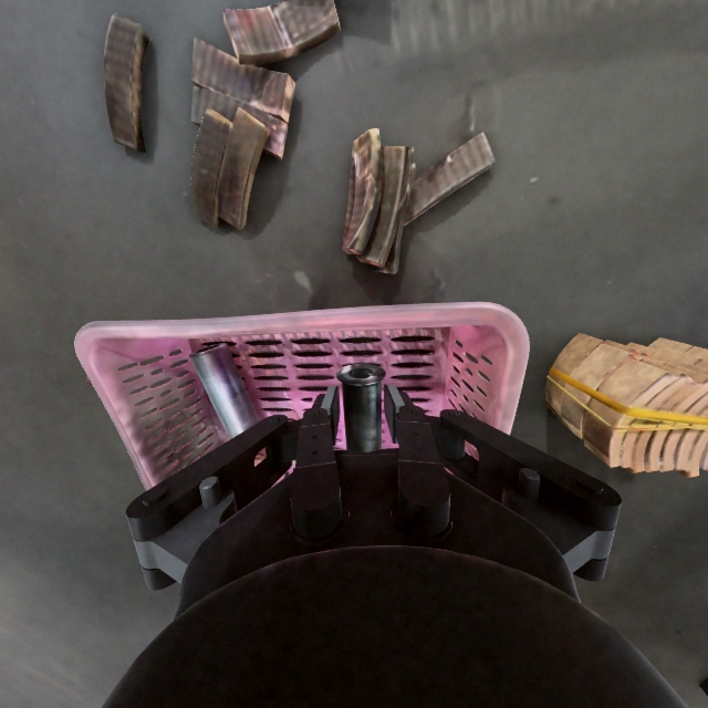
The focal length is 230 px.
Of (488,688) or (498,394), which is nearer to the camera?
(488,688)

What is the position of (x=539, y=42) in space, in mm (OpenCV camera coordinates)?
(105, -177, 130)

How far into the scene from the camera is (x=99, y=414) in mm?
270

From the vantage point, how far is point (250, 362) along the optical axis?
8.59 inches

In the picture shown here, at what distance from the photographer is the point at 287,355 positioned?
0.211 meters

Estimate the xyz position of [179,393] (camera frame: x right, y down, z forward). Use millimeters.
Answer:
(-162, 36, 212)

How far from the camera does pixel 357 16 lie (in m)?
0.134

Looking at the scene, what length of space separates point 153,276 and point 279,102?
170 mm

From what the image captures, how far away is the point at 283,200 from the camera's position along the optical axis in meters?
0.172

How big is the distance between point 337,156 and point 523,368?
0.182 meters

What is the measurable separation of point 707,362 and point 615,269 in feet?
0.246

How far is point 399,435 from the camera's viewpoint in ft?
0.268

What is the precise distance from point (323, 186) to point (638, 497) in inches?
16.06

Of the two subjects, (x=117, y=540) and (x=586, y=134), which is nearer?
(x=586, y=134)

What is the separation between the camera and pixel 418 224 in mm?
167

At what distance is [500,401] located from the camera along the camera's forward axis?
0.133 m

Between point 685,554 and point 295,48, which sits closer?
point 295,48
